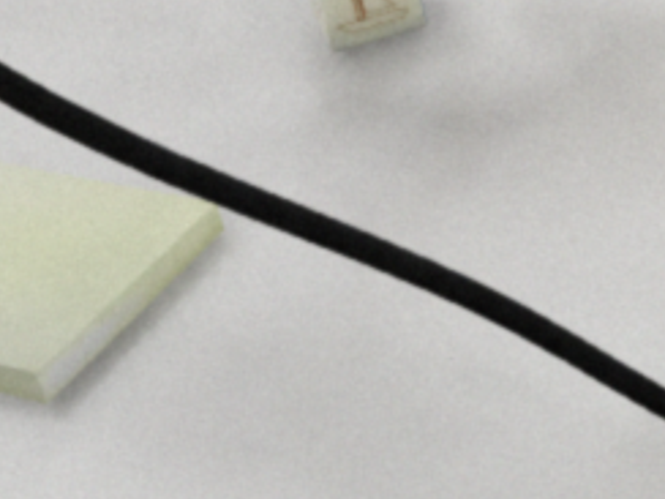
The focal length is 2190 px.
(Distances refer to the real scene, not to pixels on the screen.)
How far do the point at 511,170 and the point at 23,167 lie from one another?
0.137 metres

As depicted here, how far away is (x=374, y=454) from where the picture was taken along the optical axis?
0.498 meters

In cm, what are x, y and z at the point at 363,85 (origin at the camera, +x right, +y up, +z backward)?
(0.9, 4.8, -63.8)

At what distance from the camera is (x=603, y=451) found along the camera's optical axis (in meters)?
0.482

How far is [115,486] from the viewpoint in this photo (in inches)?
20.01

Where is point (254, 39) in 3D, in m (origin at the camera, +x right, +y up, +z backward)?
(-0.024, 0.064, -0.675)

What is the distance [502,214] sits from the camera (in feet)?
1.864

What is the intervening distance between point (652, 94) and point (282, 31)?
0.130 meters

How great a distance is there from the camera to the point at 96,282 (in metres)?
0.563

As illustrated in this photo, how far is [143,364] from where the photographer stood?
54.6 centimetres

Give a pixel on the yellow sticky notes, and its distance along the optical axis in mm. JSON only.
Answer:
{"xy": [17, 298], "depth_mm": 563}

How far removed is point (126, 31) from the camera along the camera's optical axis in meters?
0.696

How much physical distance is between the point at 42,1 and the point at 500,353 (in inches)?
10.53

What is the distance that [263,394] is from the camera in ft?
1.725
